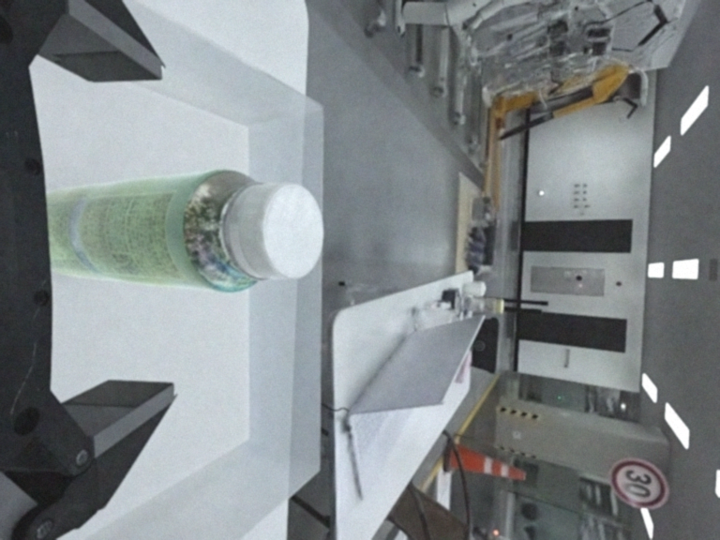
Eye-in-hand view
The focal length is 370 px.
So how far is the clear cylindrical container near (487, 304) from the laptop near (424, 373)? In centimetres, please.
95.2 centimetres
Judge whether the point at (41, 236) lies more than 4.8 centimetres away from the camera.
yes
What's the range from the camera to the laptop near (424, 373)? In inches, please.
30.1 inches
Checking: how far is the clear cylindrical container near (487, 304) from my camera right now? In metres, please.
1.614 metres
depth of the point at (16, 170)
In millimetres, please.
64 millimetres
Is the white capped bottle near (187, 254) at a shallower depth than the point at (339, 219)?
yes
